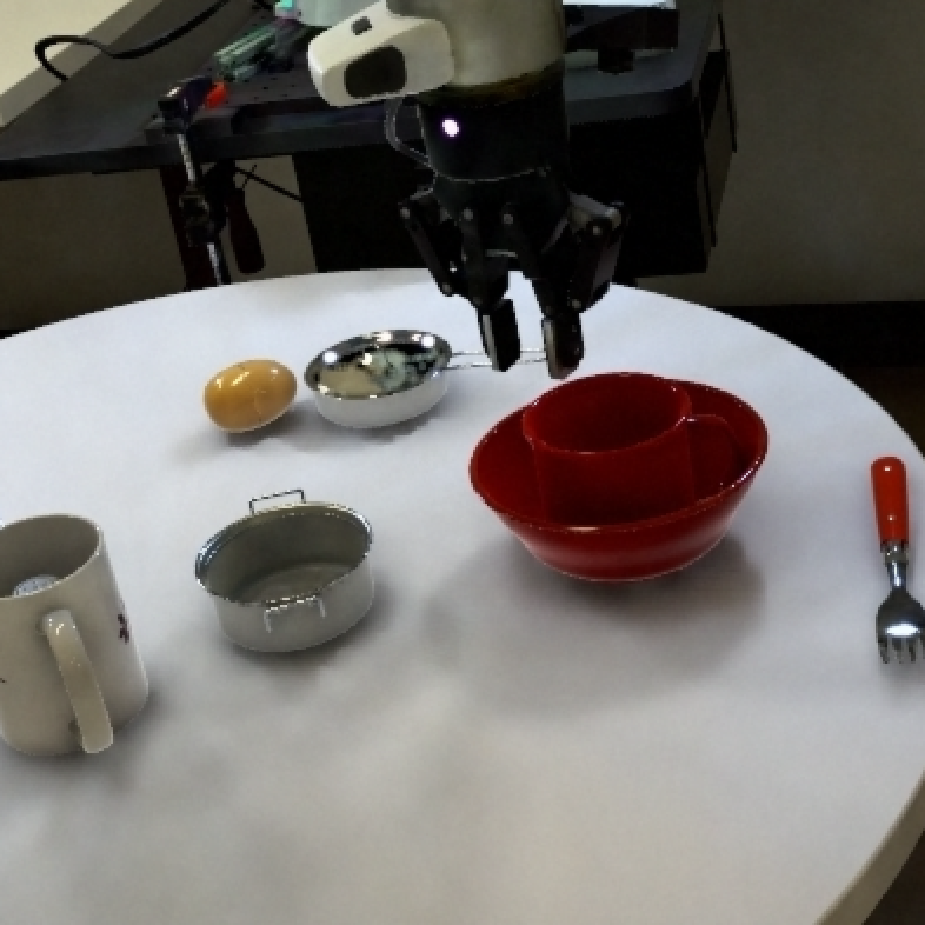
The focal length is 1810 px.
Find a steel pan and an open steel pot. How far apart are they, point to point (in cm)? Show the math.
Steel pan: pixel (415, 401), depth: about 118.2 cm
Open steel pot: pixel (325, 573), depth: about 103.9 cm
Gap in the image plane: about 11.0 cm
Depth gap = 118.2 - 103.9 = 14.3 cm
Distance = sqrt(gap in the image plane^2 + depth gap^2) = sqrt(11.0^2 + 14.3^2) = 18.0 cm
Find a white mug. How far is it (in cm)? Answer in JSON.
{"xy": [78, 693], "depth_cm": 87.5}
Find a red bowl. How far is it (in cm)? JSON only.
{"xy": [636, 554], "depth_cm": 93.8}
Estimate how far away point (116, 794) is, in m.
0.894
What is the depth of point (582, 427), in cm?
102.1
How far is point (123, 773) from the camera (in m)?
0.908
